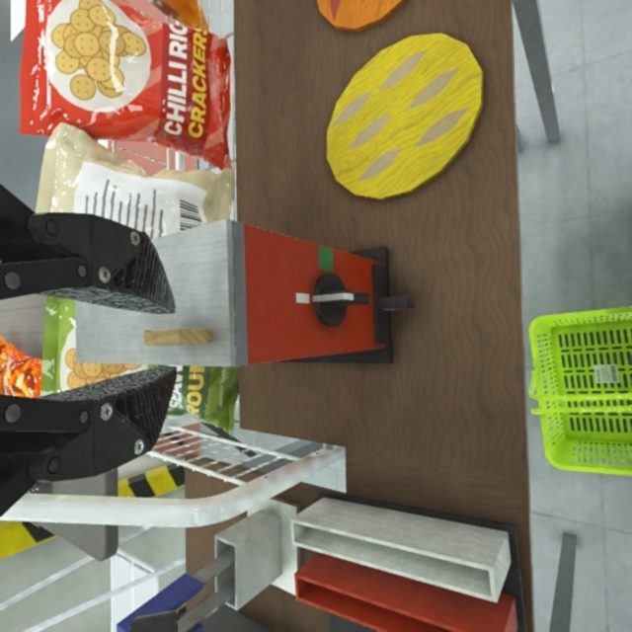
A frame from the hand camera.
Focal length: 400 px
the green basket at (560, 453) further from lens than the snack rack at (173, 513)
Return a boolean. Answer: True
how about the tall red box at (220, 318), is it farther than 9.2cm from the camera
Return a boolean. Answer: True
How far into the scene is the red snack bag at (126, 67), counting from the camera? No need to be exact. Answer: I'd say 42cm.
